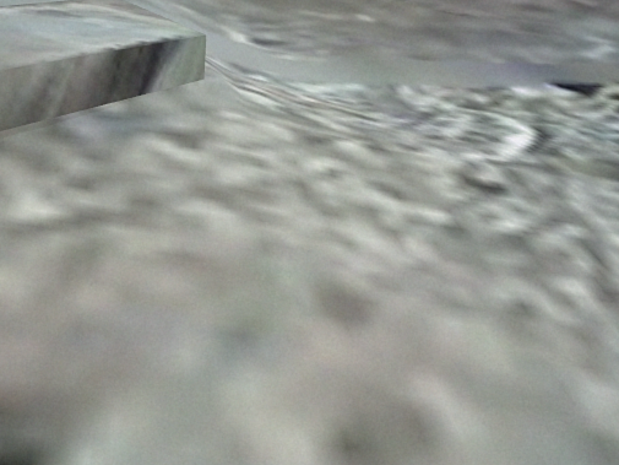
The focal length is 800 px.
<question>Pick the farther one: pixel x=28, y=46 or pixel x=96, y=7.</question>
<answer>pixel x=96, y=7</answer>
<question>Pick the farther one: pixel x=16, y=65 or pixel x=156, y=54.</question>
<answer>pixel x=156, y=54</answer>
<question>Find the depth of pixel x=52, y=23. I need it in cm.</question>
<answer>approximately 16.9 cm</answer>
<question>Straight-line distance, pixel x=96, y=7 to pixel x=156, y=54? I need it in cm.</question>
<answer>approximately 3.0 cm</answer>
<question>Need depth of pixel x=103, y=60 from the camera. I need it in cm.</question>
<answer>approximately 15.7 cm</answer>
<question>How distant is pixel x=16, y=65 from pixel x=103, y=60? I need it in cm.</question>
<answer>approximately 2.3 cm</answer>
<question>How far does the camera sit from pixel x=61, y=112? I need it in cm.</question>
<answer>approximately 15.1 cm</answer>
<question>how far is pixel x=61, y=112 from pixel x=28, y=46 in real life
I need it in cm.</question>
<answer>approximately 1.4 cm</answer>
